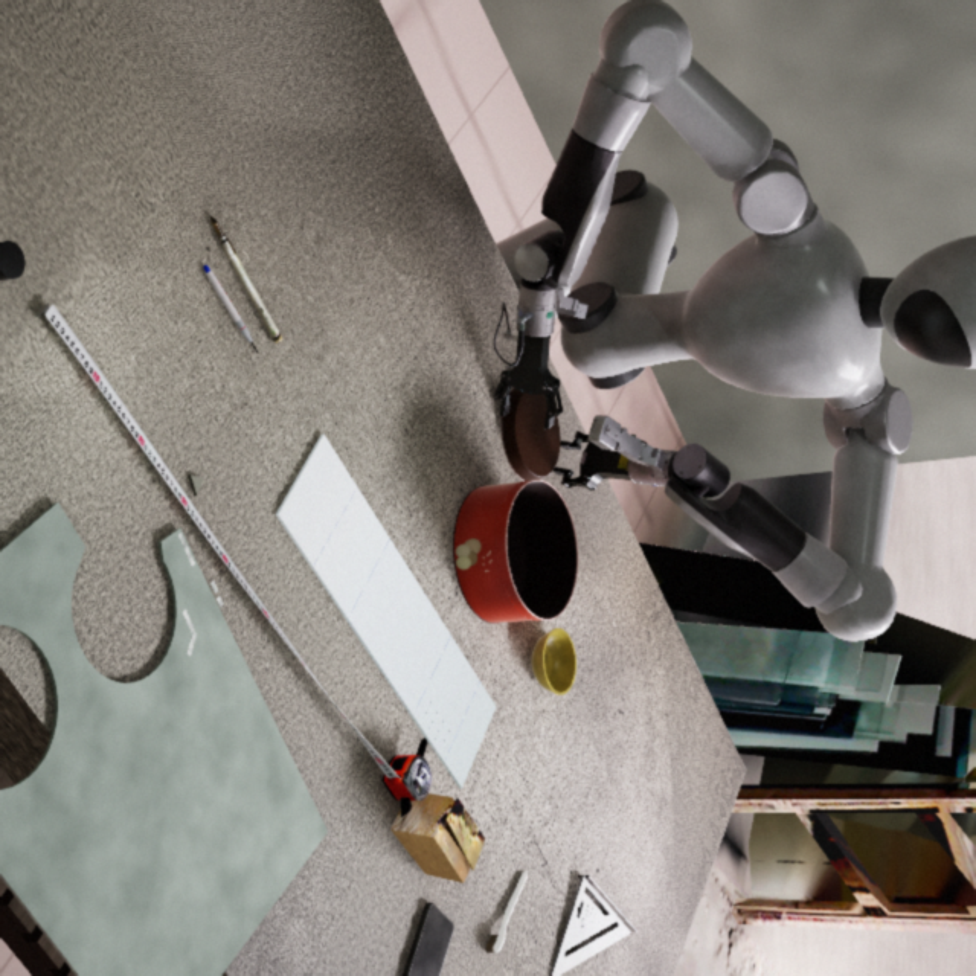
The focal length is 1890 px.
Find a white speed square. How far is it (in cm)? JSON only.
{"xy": [569, 938], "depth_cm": 293.8}
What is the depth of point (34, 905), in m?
2.01
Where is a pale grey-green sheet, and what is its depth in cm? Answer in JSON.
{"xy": [145, 780], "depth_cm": 216.8}
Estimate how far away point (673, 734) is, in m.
3.32
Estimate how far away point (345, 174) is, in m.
2.63
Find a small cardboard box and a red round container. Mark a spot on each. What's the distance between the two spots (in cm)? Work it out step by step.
Small cardboard box: pixel (446, 827), depth: about 263.4 cm
Red round container: pixel (502, 578), depth: about 273.4 cm
Offset across the image: about 35.2 cm
Depth offset = 273.4 - 263.4 = 10.0 cm
Total distance = sqrt(offset across the image^2 + depth offset^2) = sqrt(35.2^2 + 10.0^2) = 36.6 cm
